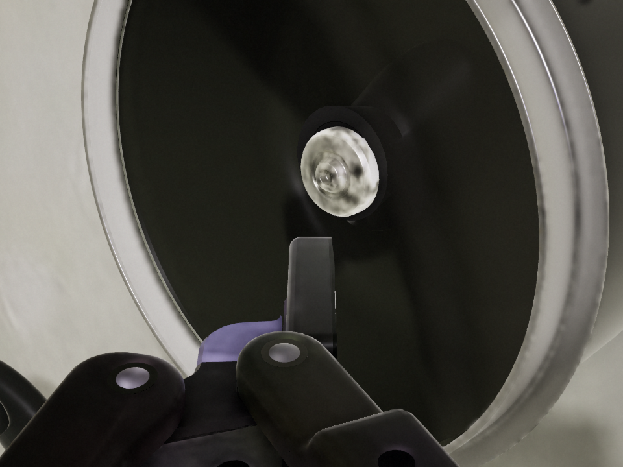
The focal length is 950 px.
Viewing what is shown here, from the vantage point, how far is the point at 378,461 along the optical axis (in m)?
0.092

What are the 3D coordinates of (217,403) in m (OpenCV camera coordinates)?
(-0.012, 0.021, 0.118)

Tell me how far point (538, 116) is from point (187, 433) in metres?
0.089

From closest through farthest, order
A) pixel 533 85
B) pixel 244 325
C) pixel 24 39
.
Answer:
pixel 244 325 → pixel 533 85 → pixel 24 39

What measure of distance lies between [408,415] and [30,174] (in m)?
0.374

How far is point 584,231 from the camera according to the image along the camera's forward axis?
0.576 feet

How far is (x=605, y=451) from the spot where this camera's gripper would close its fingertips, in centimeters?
12.8

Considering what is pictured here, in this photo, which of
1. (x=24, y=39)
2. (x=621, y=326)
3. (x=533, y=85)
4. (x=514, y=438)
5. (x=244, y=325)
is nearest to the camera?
(x=244, y=325)

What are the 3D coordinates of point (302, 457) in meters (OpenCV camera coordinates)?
(-0.001, 0.024, 0.101)

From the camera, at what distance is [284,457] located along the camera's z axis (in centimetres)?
10.6

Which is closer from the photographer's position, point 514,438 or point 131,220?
point 514,438

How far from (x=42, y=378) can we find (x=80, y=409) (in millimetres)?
406

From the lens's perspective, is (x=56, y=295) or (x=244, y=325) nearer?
(x=244, y=325)

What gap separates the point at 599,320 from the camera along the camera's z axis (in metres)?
0.200

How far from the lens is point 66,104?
0.406 m

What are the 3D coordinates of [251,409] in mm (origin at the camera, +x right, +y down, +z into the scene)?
(-7, 21, 115)

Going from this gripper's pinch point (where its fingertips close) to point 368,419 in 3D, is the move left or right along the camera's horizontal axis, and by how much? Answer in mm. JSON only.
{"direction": "left", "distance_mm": 26}

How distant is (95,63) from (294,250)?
0.122m

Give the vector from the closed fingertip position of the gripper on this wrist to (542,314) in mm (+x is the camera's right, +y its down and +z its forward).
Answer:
(11, 7, 7)

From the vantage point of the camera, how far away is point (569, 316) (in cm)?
18.3

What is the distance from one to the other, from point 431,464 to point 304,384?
0.025 m

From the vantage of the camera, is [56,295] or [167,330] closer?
[167,330]

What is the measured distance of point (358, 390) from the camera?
0.111 m

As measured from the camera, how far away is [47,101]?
0.416m

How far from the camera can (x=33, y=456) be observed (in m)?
0.099

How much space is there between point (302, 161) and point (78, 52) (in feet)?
0.623

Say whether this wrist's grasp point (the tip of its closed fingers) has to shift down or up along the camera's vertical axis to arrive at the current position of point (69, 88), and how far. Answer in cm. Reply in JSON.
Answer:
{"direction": "up", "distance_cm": 6.9}
